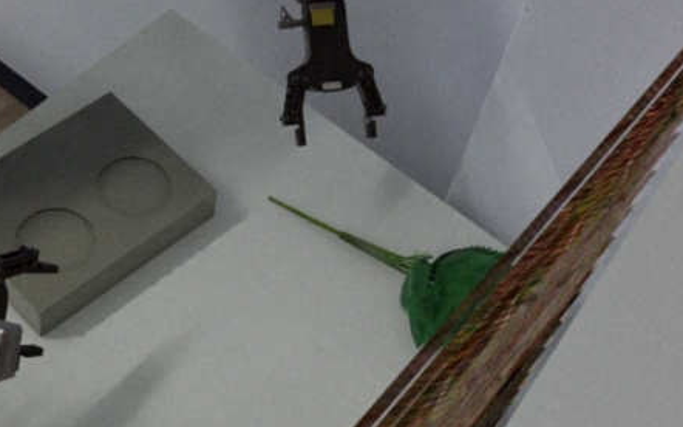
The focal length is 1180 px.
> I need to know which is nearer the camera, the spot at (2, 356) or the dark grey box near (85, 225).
spot at (2, 356)
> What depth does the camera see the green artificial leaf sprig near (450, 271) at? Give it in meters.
1.24
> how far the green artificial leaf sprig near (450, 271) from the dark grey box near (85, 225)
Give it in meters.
0.39
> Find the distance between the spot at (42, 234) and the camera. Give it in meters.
1.22
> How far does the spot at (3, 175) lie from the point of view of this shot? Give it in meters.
1.25
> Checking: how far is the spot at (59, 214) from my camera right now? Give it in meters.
1.24
